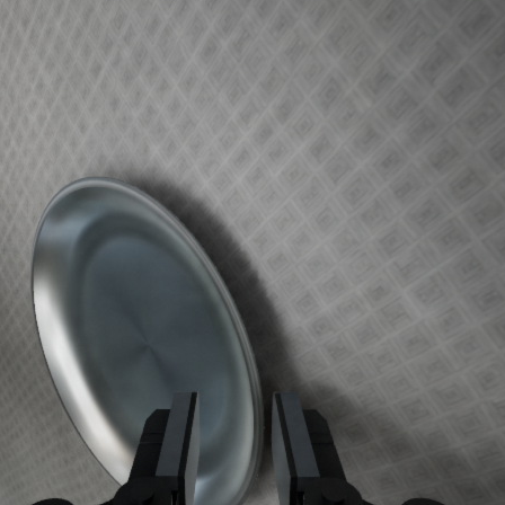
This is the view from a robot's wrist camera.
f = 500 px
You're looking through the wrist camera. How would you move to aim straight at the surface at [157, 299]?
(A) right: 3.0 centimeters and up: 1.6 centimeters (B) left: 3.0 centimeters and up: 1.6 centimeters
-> (B) left: 3.0 centimeters and up: 1.6 centimeters
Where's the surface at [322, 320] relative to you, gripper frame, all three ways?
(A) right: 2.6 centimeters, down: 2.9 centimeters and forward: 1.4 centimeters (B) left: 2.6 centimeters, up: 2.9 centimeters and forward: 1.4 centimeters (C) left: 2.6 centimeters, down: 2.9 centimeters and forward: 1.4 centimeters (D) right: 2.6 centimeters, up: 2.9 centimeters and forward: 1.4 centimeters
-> (D) right: 2.6 centimeters, up: 2.9 centimeters and forward: 1.4 centimeters
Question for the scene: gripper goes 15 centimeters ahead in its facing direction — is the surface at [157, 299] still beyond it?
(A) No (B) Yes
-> (A) No
